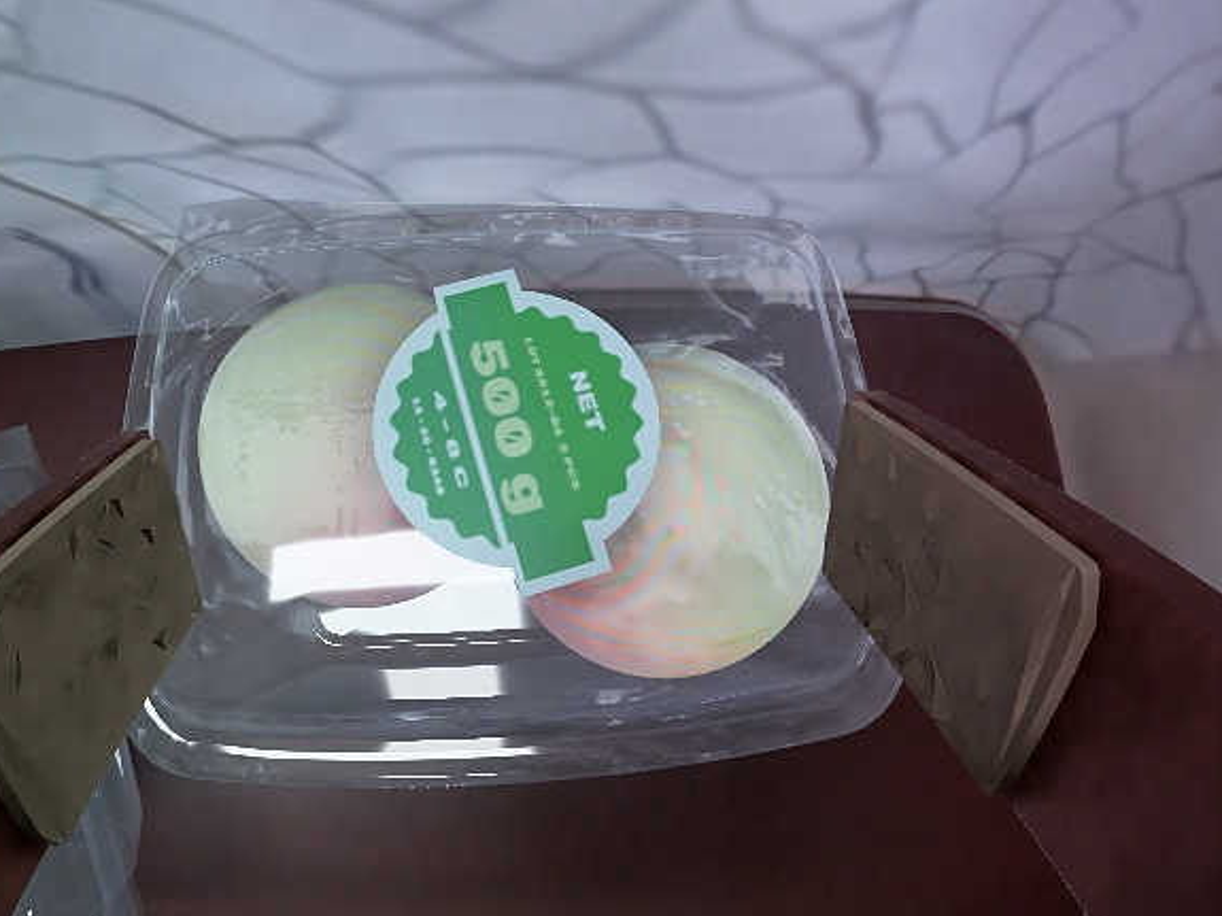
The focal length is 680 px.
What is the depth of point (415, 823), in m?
0.169
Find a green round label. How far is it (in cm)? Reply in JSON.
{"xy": [521, 409], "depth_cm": 11.9}
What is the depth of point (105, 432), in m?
0.196
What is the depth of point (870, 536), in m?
0.066
